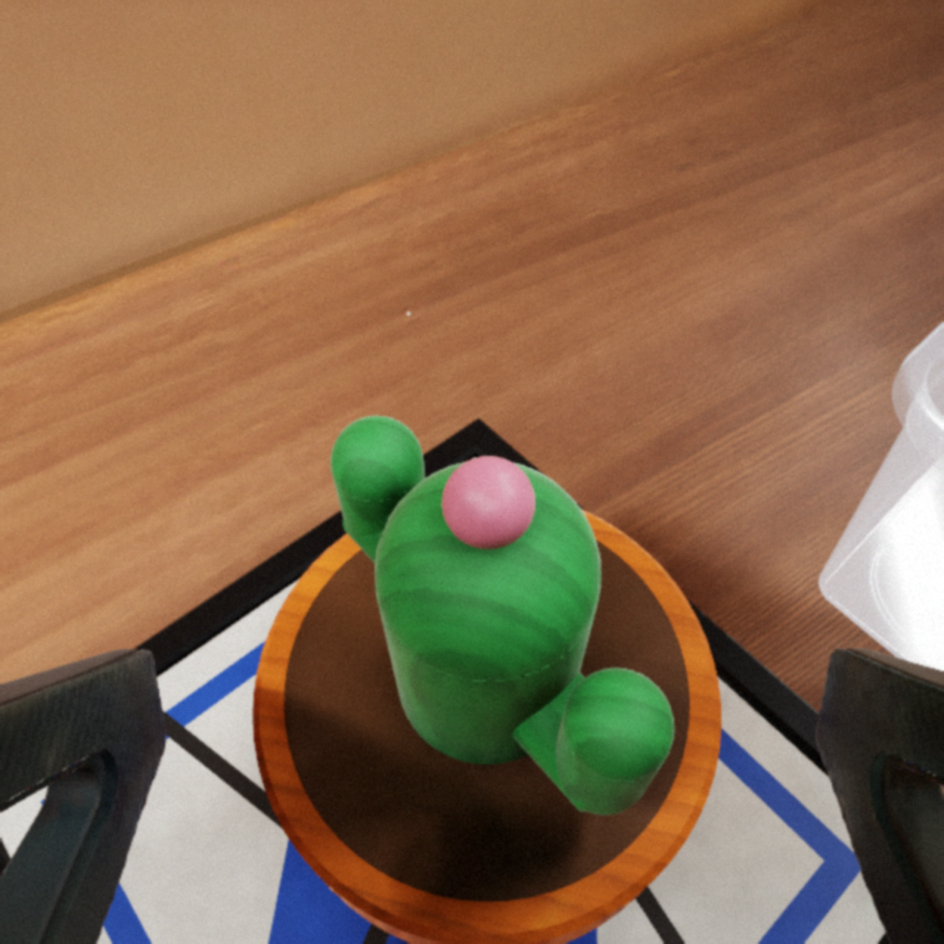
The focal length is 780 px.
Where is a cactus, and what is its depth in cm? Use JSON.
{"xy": [567, 769], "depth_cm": 7.4}
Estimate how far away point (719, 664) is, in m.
0.16
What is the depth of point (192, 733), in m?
0.15
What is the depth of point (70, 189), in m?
0.33
